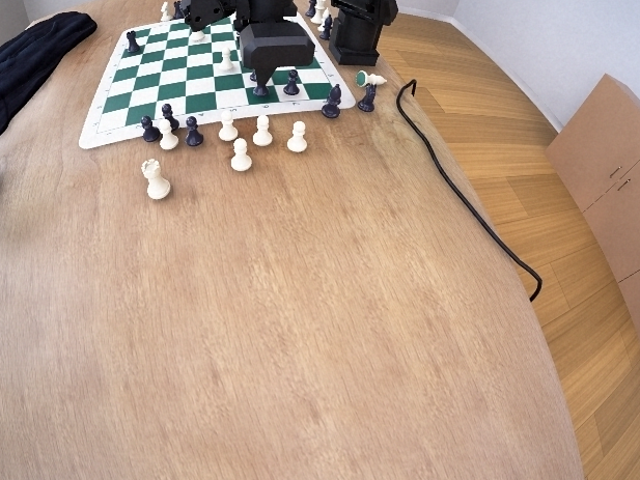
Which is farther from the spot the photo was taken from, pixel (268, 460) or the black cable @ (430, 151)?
The black cable @ (430, 151).

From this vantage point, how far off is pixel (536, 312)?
1126 millimetres.

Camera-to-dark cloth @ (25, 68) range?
333 millimetres.

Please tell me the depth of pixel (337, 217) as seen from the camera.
291 millimetres.

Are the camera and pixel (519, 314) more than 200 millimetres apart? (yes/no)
Yes.

